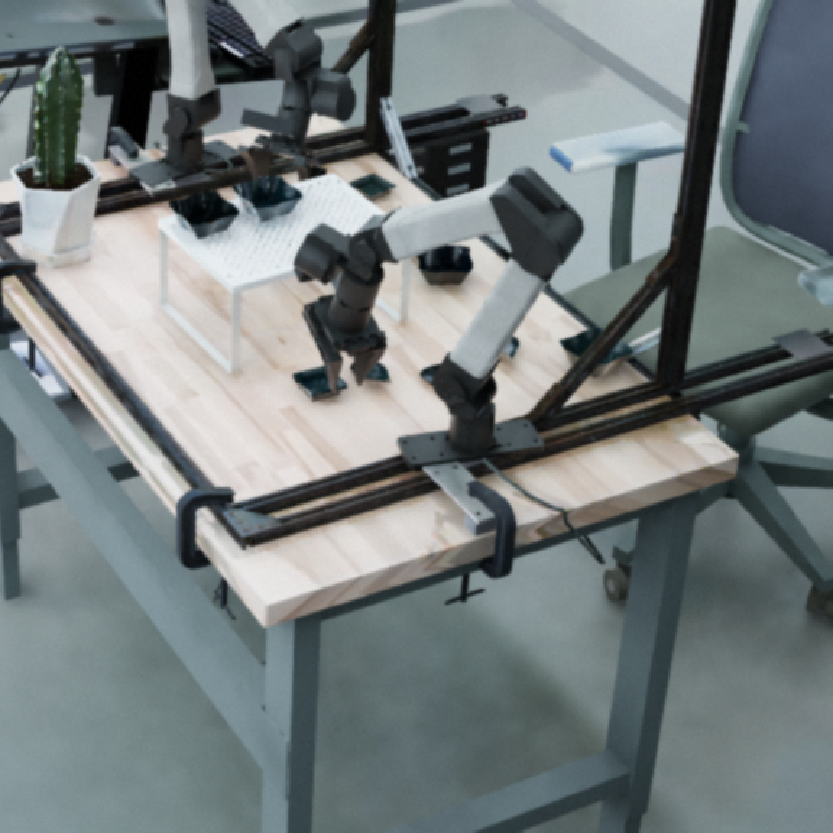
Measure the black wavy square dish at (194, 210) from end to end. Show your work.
True span ≈ 8.8 cm
Edges: (178, 222), (232, 204)
Apparent span = sqrt((232 - 178)^2 + (222 - 204)^2) = 57 px
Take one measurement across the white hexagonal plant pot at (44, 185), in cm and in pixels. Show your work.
True span ≈ 28.6 cm
Edges: (40, 79), (68, 251)
Apparent span = sqrt((68 - 40)^2 + (251 - 79)^2) = 174 px
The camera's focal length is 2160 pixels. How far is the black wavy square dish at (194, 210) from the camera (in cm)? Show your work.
Distance = focal length * true span / apparent span = 2160 * 8.8 / 57 = 333.5 cm
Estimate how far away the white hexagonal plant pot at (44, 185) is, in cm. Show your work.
Distance = focal length * true span / apparent span = 2160 * 28.6 / 174 = 355.0 cm
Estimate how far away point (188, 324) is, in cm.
331.8
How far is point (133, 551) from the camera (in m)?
3.320
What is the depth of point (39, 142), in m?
3.380
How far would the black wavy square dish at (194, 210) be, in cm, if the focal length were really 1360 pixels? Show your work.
Distance = focal length * true span / apparent span = 1360 * 8.8 / 57 = 210.0 cm
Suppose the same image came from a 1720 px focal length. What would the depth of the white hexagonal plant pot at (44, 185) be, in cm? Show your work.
Distance = focal length * true span / apparent span = 1720 * 28.6 / 174 = 282.7 cm
